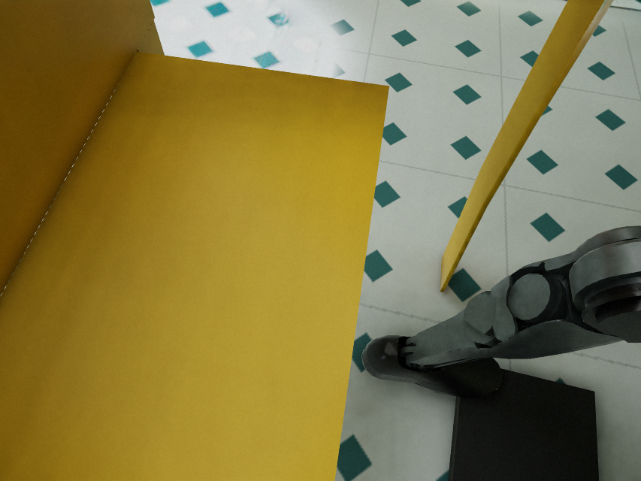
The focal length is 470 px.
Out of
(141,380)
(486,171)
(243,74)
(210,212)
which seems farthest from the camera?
(486,171)

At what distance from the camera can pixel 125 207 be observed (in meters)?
0.37

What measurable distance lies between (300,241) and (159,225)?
0.11 metres

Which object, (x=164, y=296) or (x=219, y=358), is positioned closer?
(x=219, y=358)

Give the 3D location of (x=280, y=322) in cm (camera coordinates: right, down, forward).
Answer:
(-2.8, 5.6, 32.5)

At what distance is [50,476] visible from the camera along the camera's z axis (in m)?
0.27

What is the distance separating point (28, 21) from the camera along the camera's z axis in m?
0.31

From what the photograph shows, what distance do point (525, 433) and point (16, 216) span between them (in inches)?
26.39

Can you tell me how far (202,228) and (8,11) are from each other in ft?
0.61

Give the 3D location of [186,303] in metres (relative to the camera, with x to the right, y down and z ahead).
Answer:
(-0.094, 0.044, 0.330)

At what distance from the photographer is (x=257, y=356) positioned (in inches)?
12.29

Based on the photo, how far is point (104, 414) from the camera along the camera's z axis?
291 mm

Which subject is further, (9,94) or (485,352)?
(485,352)

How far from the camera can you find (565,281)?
467mm

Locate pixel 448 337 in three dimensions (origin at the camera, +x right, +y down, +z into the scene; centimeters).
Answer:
(15.9, 12.1, 58.6)

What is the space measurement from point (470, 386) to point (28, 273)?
0.57m

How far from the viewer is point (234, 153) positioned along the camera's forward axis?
398 mm

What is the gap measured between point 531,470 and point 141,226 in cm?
60.3

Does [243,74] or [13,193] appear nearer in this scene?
[13,193]

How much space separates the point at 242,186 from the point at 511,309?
0.31 metres

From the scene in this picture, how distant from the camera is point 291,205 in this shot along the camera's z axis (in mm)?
373

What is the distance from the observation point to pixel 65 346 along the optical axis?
1.023 feet

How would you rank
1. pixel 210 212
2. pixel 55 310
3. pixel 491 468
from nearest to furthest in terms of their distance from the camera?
1. pixel 55 310
2. pixel 210 212
3. pixel 491 468
